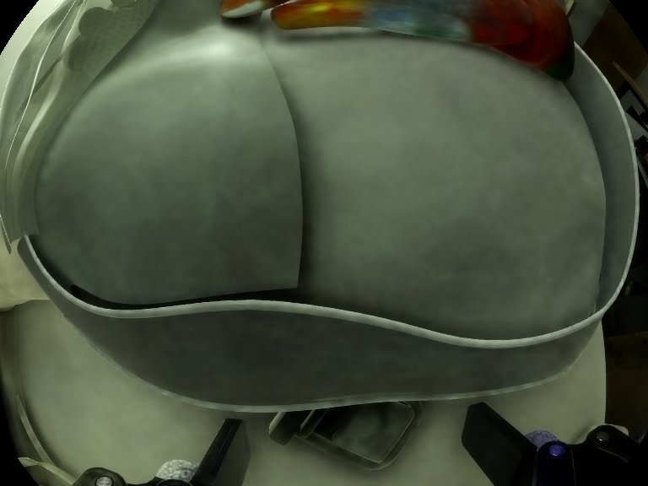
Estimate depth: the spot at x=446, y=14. 0.064 meters
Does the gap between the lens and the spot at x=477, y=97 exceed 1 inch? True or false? true
